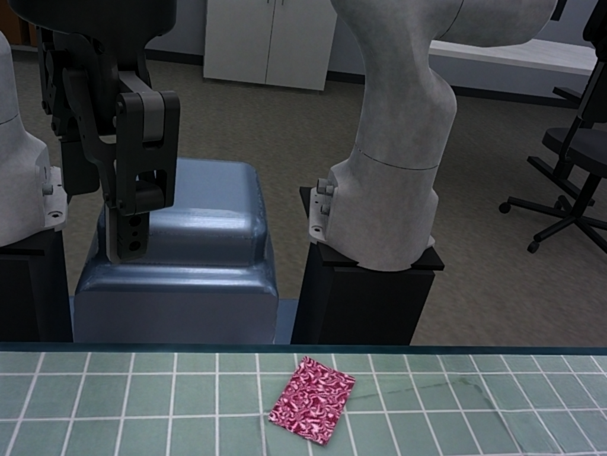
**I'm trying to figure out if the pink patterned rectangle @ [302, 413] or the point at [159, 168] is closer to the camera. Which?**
point at [159, 168]

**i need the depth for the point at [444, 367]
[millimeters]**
528

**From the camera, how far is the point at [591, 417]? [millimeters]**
502

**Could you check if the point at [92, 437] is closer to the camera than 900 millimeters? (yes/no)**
Yes

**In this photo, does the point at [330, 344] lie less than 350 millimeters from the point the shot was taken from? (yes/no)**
No

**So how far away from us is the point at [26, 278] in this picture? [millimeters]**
581

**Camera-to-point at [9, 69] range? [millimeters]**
523

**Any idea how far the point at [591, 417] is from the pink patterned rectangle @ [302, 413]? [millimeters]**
294

